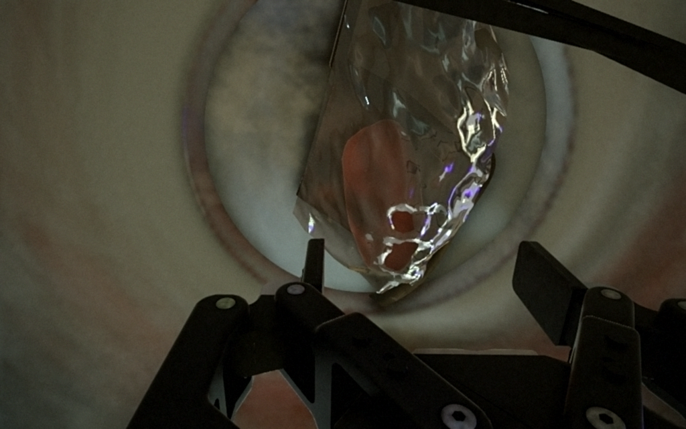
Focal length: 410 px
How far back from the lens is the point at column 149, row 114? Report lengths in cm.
16.2 centimeters
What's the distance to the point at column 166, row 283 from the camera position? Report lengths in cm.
16.5 centimeters
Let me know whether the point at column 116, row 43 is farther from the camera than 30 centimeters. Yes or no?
No
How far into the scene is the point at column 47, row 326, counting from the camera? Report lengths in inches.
4.0 inches
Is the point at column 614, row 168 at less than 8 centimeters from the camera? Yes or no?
No
